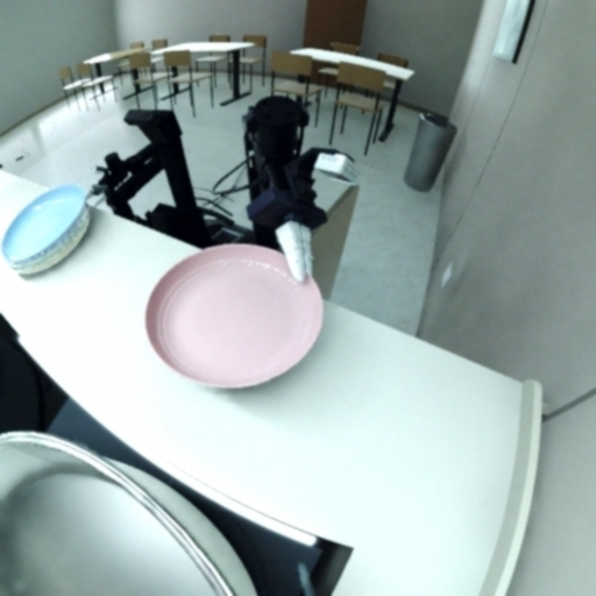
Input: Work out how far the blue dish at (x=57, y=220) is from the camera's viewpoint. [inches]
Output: Approx. 17 in.
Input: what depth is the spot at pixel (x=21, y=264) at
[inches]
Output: Approx. 14 in.
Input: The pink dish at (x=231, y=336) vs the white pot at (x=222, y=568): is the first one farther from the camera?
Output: Yes.
